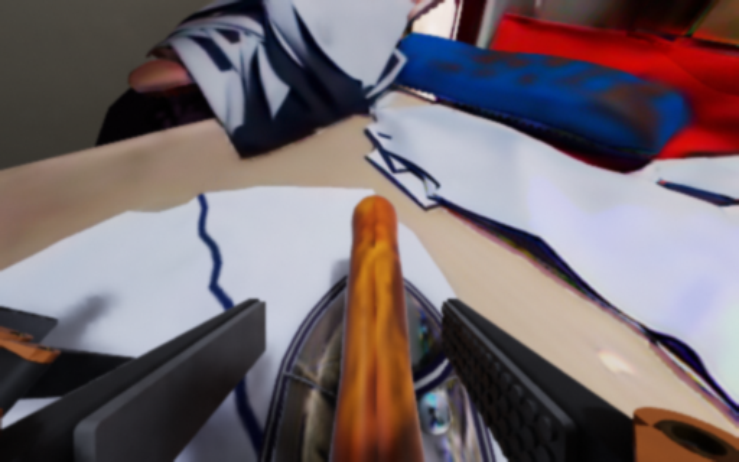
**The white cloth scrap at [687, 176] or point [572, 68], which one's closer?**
The white cloth scrap at [687, 176]

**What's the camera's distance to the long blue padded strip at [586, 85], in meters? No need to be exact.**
0.37 meters

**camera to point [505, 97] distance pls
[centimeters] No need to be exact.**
44 centimeters

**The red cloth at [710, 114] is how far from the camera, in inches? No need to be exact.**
13 inches

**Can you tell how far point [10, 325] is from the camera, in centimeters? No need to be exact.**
17 centimeters

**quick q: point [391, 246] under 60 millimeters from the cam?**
No

